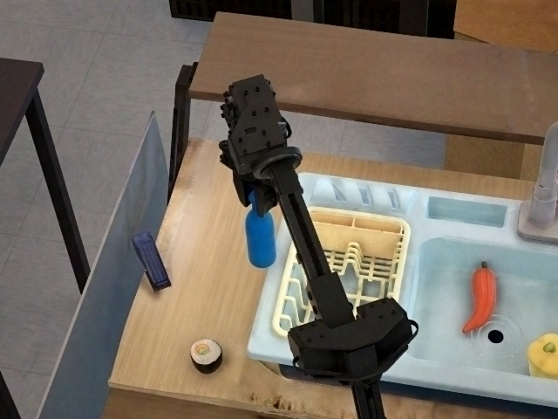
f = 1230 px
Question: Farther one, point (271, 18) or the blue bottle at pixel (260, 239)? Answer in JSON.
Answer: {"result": "point (271, 18)"}

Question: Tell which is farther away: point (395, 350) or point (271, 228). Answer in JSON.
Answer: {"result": "point (271, 228)"}

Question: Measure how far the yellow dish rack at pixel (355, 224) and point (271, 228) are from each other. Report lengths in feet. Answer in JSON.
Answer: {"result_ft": 0.5}

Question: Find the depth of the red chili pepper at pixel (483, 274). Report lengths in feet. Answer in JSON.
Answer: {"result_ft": 4.7}

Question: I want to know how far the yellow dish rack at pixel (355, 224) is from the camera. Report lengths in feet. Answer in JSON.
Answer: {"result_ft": 4.7}

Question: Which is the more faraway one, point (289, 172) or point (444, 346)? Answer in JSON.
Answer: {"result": "point (444, 346)"}

